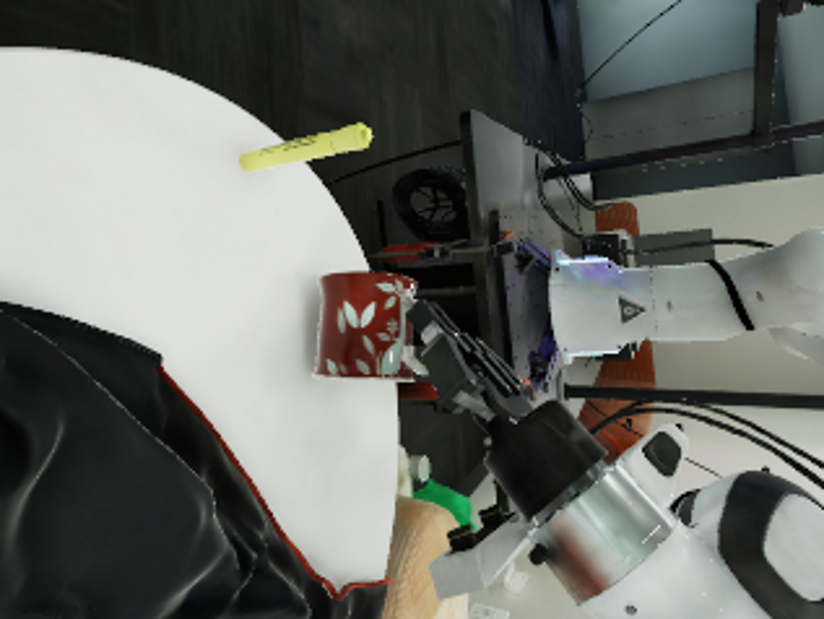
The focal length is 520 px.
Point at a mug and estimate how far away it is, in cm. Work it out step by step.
Location: (352, 349)
Edges: (370, 382), (375, 270)
Apparent size = √((375 - 370)² + (382 - 270)²) = 112 px
Actual size ≈ 9.3 cm
Distance = focal length · actual size / apparent size = 520 · 9.3 / 112 = 43.2 cm
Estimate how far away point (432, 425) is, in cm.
228.5
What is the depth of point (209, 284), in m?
0.389
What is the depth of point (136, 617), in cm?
27.1
